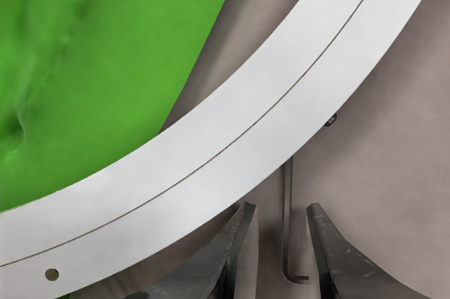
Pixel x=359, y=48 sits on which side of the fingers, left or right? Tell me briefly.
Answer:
Right, judging by the image.
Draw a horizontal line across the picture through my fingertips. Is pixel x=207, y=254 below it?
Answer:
Yes.
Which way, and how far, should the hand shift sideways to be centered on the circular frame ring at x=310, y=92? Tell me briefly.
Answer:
0.3 inches right, approximately.
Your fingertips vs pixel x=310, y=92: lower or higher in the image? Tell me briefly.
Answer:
In the image, the fingertips appear lower than pixel x=310, y=92.
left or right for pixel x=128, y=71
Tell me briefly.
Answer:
Should be left.
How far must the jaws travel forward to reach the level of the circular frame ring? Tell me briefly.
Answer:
Approximately 0.3 inches.
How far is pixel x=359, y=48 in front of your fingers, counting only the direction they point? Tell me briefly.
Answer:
Approximately 0.7 inches.
